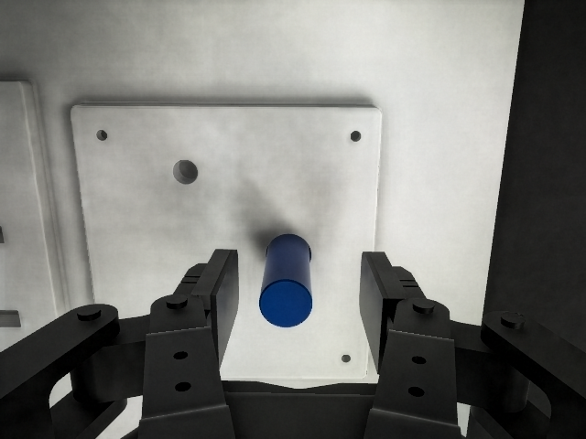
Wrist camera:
How far are the spot at pixel column 469, row 262 and the blue cylinder at column 283, row 260 from each other?
A: 160 millimeters B: 82 millimeters C: 42 millimeters
Answer: B
Tell me how far it is between the spot at pixel column 417, row 245 and the spot at pixel column 510, row 371.
A: 130 millimeters B: 62 millimeters C: 190 millimeters D: 90 millimeters
Answer: D
Please tell me the depth of the spot at pixel column 429, row 397 as seen from the camera.
A: 114 millimeters B: 29 millimeters C: 72 millimeters D: 45 millimeters
Answer: C
I want to know how far the spot at pixel column 152, row 224 is from the spot at pixel column 274, row 230.
A: 94 millimeters B: 11 millimeters C: 46 millimeters D: 22 millimeters
Answer: C
distance from the spot at pixel column 387, row 433 to the spot at pixel column 429, row 397?
A: 14 millimeters B: 30 millimeters C: 64 millimeters D: 138 millimeters
Answer: A
Report the depth value at the blue cylinder at column 283, row 260.
A: 75 millimeters B: 36 millimeters C: 155 millimeters
Answer: C
